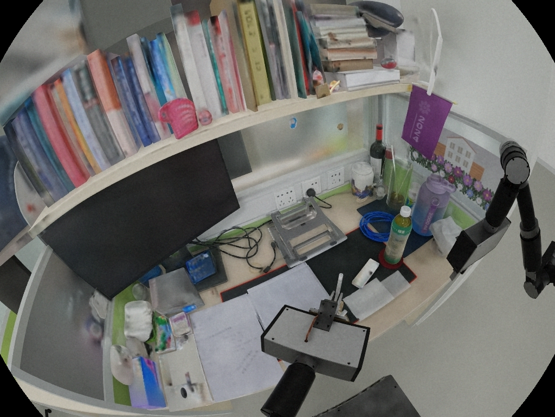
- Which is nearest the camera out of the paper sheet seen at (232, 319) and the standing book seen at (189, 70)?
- The standing book, I think.
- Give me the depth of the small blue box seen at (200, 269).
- It's roughly 0.691 m from the lens.
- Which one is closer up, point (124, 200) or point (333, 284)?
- Point (124, 200) is nearer the lens.
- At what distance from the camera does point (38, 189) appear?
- That's 0.296 m.
